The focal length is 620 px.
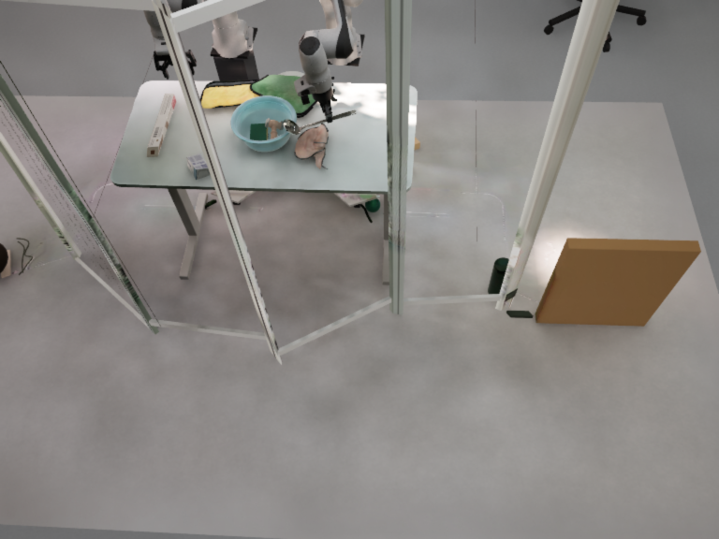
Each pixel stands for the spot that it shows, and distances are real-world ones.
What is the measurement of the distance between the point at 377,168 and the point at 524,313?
0.996 metres

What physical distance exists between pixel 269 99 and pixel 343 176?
0.454 metres

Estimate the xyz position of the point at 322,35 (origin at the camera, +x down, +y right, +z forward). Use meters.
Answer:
(-0.788, -0.124, 2.099)

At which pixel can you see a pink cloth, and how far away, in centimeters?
(314, 144), 245.2 centimeters

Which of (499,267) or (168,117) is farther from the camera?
(499,267)

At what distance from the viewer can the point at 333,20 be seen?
100.79 inches

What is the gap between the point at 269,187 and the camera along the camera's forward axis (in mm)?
2376

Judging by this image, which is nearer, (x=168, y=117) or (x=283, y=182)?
(x=283, y=182)

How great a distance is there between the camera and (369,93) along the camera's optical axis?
8.649ft

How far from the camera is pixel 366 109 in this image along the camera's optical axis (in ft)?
8.483

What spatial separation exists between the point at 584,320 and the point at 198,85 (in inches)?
78.25

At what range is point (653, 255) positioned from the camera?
233.7 centimetres

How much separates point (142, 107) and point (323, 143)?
0.817 meters

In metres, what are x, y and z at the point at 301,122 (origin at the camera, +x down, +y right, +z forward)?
(-0.604, -0.236, 2.557)

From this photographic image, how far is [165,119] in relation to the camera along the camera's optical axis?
2524 mm

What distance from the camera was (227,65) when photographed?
281.7cm

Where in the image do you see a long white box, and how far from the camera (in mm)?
(168, 107), 2562 mm

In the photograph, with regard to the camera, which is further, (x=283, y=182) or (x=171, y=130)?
(x=171, y=130)

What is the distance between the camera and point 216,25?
2669 mm
